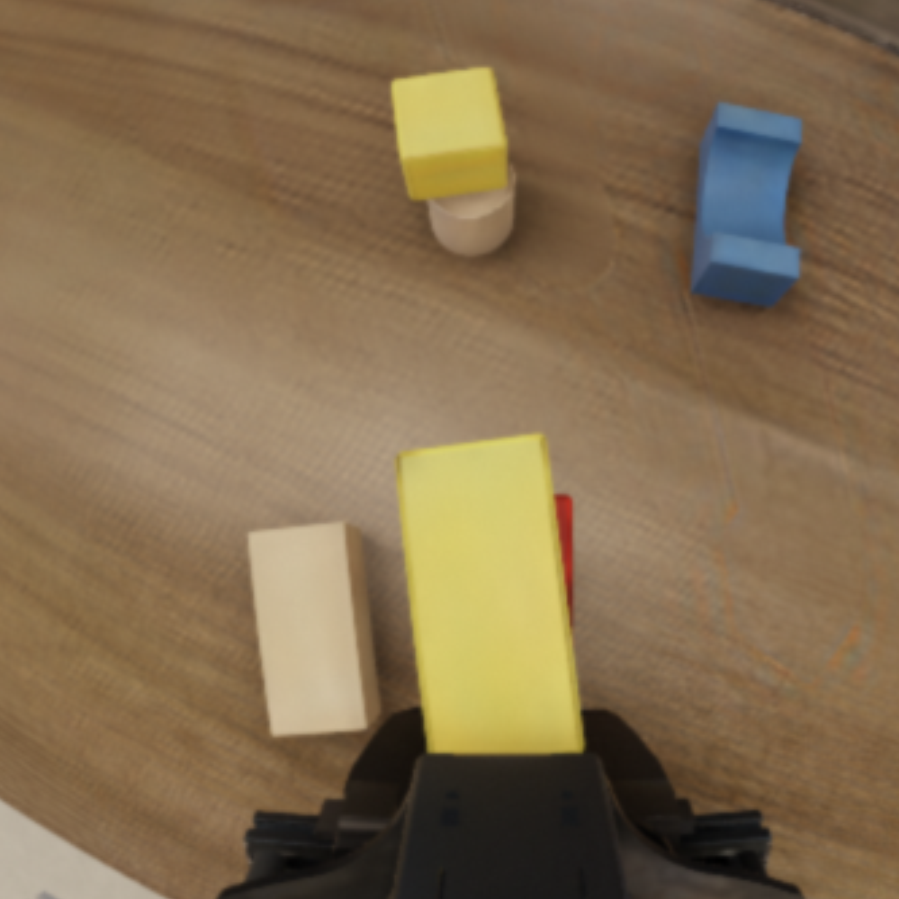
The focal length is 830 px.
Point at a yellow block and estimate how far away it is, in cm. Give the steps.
Position in the image: (457, 141)
Opposite edges: (397, 141), (504, 126)
Span in pixels = sqrt((504 - 397)^2 + (141 - 126)^2) = 108 px
Real span ≈ 3.1 cm
Depth = focal length * real span / span in pixels = 830 * 3.1 / 108 = 23.8 cm
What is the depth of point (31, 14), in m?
0.304
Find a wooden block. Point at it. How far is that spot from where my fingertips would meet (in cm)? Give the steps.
Where the fingertips would meet: pixel (505, 750), depth ≈ 18.6 cm
Wooden block: pixel (298, 606), depth ≈ 22.8 cm
Forward = object depth - fingertip depth = 22.8 - 18.6 = 4.2 cm
Right of the fingertips ≈ -5.9 cm
Down from the fingertips ≈ -2.6 cm
Distance = sqrt(forward^2 + right^2 + down^2) = sqrt(4.2^2 + (-5.9)^2 + (-2.6)^2) = 7.7 cm
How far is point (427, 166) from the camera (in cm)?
22.7
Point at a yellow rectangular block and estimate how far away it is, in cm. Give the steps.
Position in the image: (476, 684)
Opposite edges: (410, 611), (566, 591)
Span in pixels = sqrt((566 - 410)^2 + (611 - 591)^2) = 157 px
Real span ≈ 2.9 cm
Depth = focal length * real span / span in pixels = 830 * 2.9 / 157 = 15.3 cm
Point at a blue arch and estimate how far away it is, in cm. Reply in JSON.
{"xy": [732, 136], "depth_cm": 25.9}
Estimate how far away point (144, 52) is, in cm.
29.7
